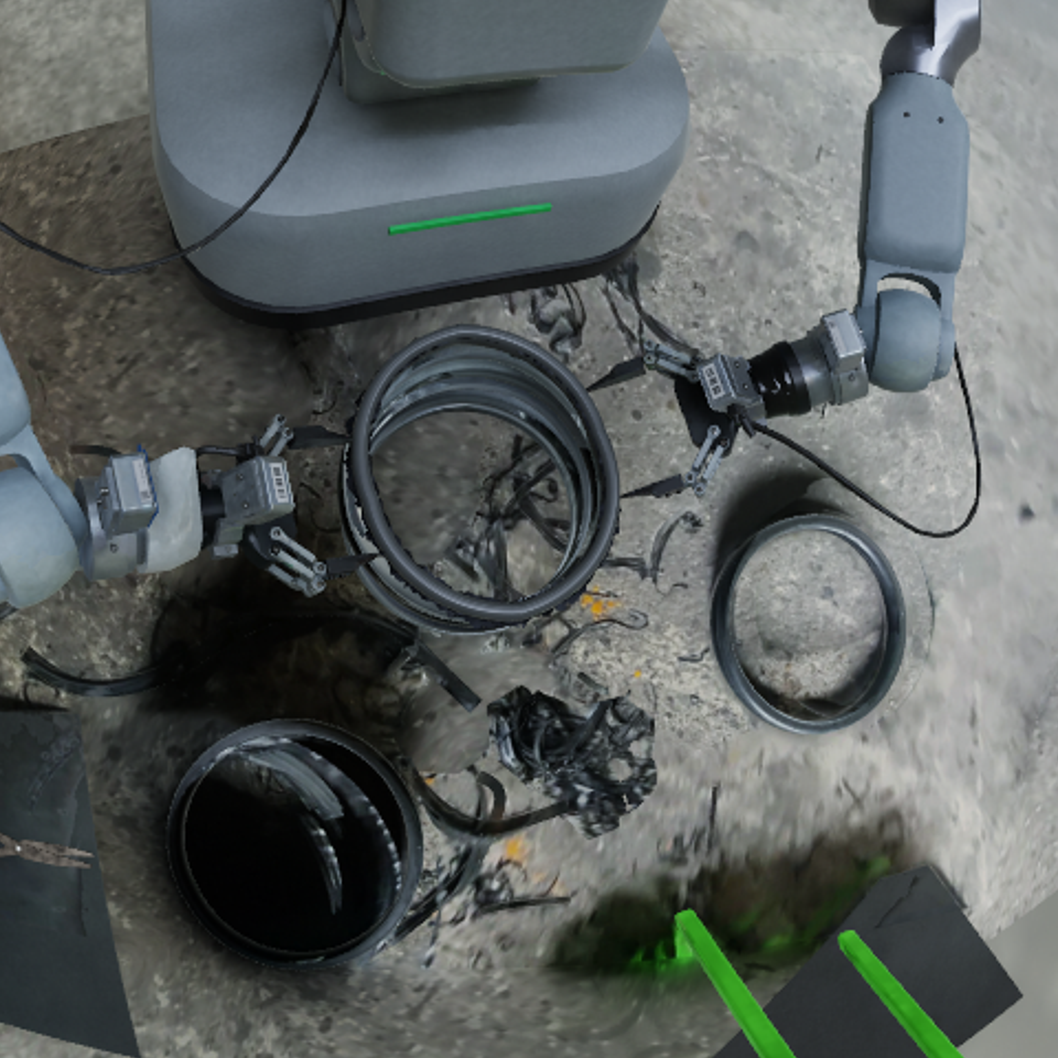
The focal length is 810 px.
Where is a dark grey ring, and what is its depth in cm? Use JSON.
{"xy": [565, 596], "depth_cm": 67.8}
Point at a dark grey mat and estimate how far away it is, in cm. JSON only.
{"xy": [25, 913], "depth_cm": 67.0}
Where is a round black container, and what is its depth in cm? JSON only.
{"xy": [245, 732], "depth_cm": 74.6}
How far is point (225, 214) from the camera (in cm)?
67.4
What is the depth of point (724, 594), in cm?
87.3
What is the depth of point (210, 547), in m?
0.58
